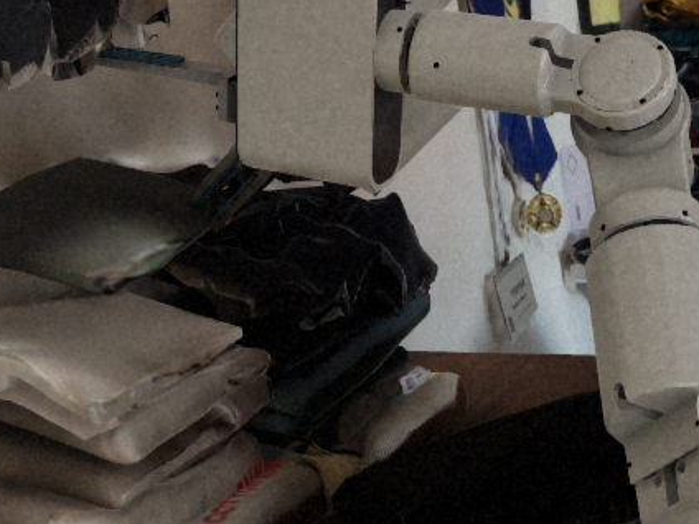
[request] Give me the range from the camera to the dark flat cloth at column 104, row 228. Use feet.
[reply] 4
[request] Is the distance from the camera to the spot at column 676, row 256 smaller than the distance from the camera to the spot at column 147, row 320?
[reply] Yes
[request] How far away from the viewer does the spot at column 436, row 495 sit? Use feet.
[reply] 4
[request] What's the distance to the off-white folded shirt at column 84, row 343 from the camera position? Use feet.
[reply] 4
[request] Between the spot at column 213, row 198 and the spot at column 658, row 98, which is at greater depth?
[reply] spot at column 213, row 198
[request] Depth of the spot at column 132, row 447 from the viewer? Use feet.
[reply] 4
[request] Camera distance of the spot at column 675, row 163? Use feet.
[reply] 3
